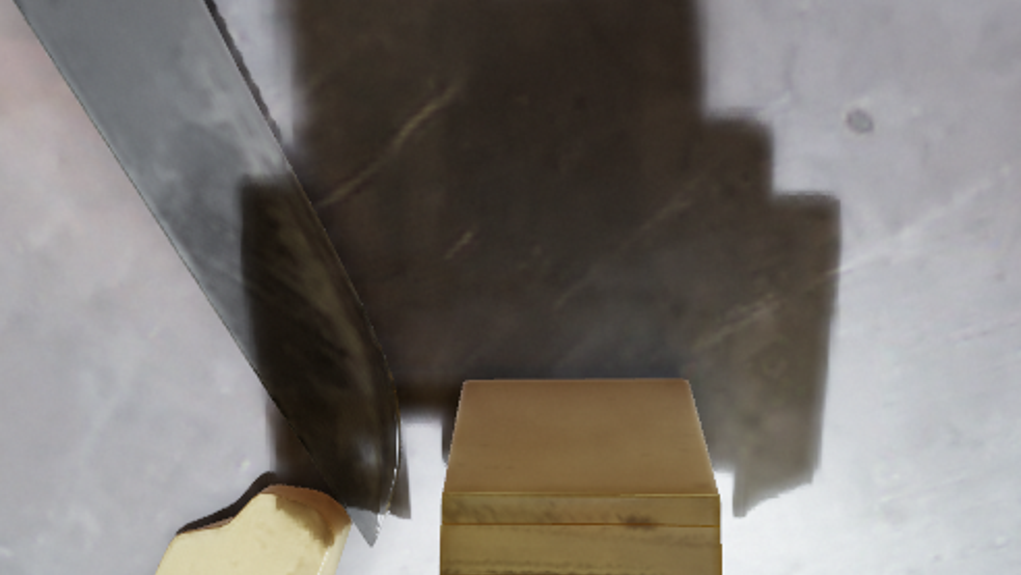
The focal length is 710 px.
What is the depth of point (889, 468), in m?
0.189
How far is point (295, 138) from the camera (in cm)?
16.8
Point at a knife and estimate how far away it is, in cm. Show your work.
Location: (231, 218)
Edge pixels: (186, 269), (305, 191)
Size in the image = sqrt((305 - 186)^2 + (269 - 191)^2) = 142 px
Actual size: about 3.5 cm
Depth = focal length * actual size / size in the image = 710 * 3.5 / 142 = 17.5 cm
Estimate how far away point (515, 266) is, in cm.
17.6
